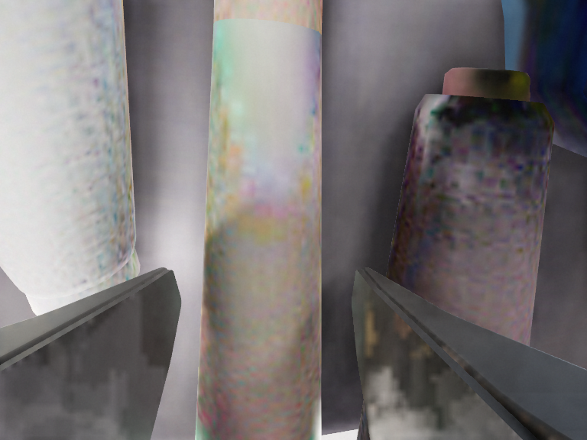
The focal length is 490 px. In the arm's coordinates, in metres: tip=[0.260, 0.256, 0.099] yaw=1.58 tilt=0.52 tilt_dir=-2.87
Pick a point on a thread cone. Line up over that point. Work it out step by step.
Thread cone: pixel (255, 96)
Spot straight below the gripper: (279, 255)
Offset right in the picture ≈ -0.001 m
Offset up in the picture ≈ 0.038 m
Picture right, in the arm's axes = (cos(yaw), sin(yaw)) = (cos(1.58), sin(1.58)) = (-0.009, 1.000)
Picture up, in the arm's axes = (-sin(yaw), cos(yaw)) = (-1.000, -0.009)
Move = offset right × picture right + offset up × picture up = -0.001 × (-0.009, 1.000) + 0.038 × (-1.000, -0.009) = (-0.038, -0.001) m
Target = tip + move = (0.260, 0.256) + (-0.038, -0.001) = (0.222, 0.255) m
Distance to move = √((-0.038)² + (-0.001)²) = 0.038 m
Lined up to begin with (within 0.02 m)? 0.038 ≥ 0.02, so no
